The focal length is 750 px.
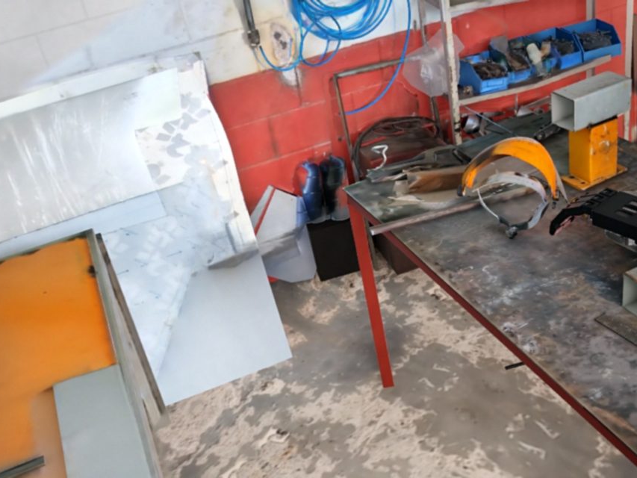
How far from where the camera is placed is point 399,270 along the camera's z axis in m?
3.488

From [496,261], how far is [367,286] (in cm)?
74.9

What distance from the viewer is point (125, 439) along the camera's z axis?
165.1 centimetres

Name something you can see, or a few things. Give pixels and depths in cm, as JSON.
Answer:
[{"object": "steel framing square", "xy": [636, 338], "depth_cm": 164.1}, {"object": "yellow face shield", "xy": [530, 160], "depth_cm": 199.5}, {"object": "grey rectangular tube", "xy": [601, 104], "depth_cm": 209.9}, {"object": "yellow steel post", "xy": [593, 141], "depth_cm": 213.7}]

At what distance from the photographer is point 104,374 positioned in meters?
1.861

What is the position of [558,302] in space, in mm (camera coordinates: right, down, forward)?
(583, 153, 1800)

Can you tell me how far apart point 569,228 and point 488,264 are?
0.876 ft

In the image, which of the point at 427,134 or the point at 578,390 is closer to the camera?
the point at 578,390

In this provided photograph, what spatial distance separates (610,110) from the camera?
212.3 centimetres

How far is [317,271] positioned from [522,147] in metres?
1.755

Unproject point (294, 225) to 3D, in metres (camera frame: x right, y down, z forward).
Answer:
(-0.113, -0.065, 3.551)

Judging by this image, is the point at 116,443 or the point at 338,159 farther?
the point at 338,159

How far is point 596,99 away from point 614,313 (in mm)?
672

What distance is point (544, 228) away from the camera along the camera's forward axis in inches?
81.53

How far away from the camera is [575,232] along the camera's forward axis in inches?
79.85

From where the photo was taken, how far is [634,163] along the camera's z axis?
89.56 inches

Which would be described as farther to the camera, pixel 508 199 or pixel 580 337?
pixel 508 199

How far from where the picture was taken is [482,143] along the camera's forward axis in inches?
101.46
